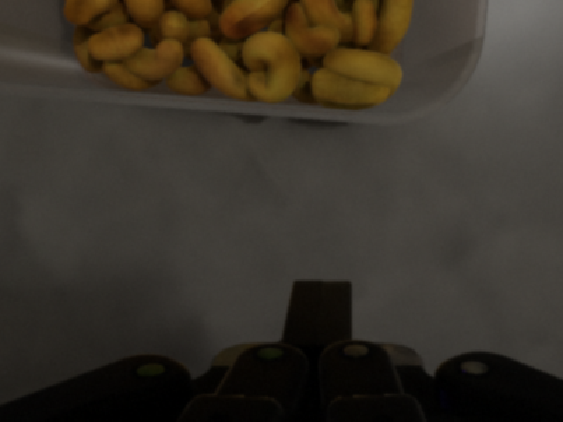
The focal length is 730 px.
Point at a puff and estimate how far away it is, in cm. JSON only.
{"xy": [278, 76], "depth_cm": 29.2}
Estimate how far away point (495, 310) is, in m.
0.346
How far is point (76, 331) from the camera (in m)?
0.339
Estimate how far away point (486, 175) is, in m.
0.342
